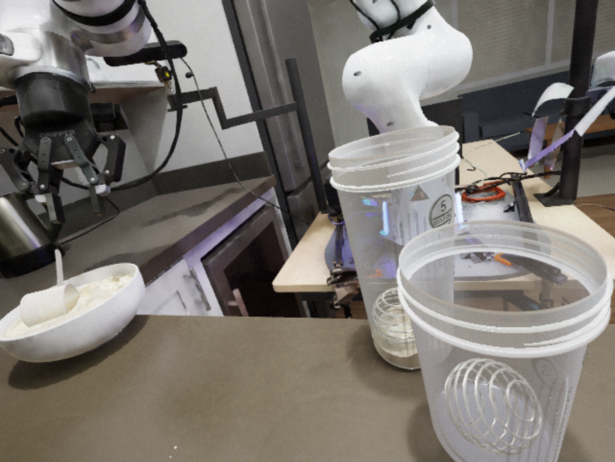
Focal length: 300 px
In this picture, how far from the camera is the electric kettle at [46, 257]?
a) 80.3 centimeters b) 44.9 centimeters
a) 80.3 centimeters
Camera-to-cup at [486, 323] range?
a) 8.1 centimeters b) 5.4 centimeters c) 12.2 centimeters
c) 12.2 centimeters
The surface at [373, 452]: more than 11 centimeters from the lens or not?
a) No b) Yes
b) Yes
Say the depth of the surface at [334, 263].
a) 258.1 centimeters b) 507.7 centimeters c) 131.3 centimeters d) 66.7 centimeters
d) 66.7 centimeters
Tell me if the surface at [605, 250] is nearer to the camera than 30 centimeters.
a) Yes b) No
b) No
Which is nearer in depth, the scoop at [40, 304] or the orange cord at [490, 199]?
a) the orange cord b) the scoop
b) the scoop
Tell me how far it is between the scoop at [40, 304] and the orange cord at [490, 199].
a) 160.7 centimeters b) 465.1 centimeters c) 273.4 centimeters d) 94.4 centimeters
d) 94.4 centimeters
